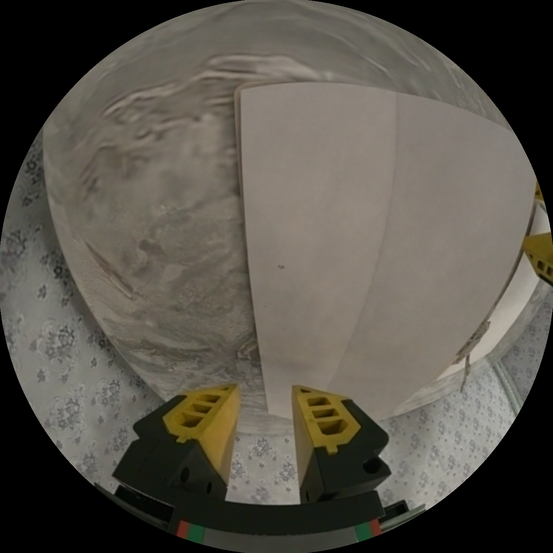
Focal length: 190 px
**Does the spot at pixel x=370, y=309 lie beyond 140 mm of the camera?**
No.

**in the picture how much farther away the spot at pixel x=459, y=376 is than the spot at pixel x=153, y=274
I need it in millimetres.**
163 mm.

**How far does the camera sit from the spot at pixel x=85, y=276 in millimetres?**
89 mm.

**Which one is closer to the lens, the spot at pixel x=283, y=390 or the spot at pixel x=231, y=392, in this image?**
The spot at pixel x=231, y=392.

**So how far away from us is the spot at pixel x=233, y=222 in this picture in millimetres?**
76 mm.

